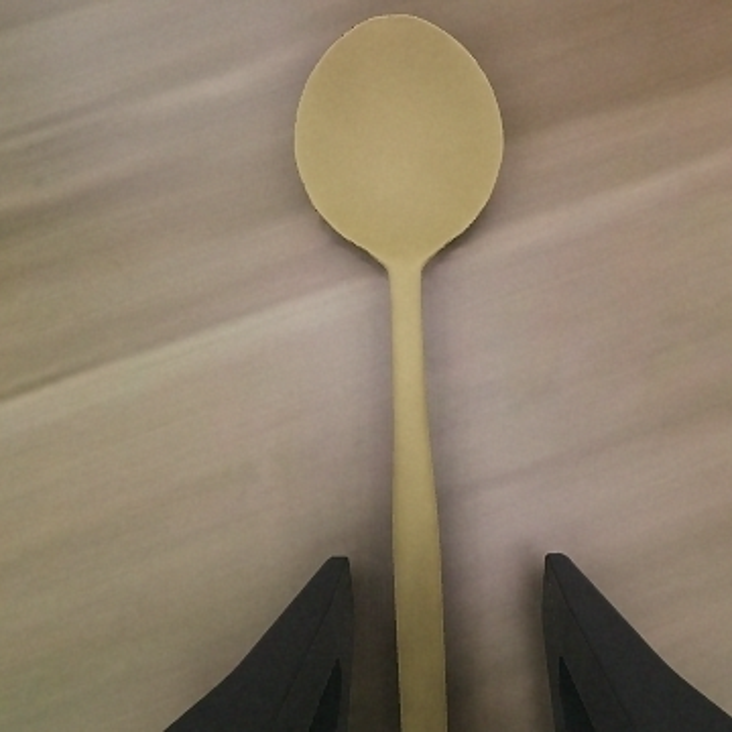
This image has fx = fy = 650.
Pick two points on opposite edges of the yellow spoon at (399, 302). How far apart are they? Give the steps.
Real span ≈ 12.4 cm
Edges: (399, 14), (399, 686)
Apparent span = 686 − 14 = 672 px
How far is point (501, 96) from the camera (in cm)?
14.2
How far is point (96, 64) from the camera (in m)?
0.143
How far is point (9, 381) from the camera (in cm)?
13.2
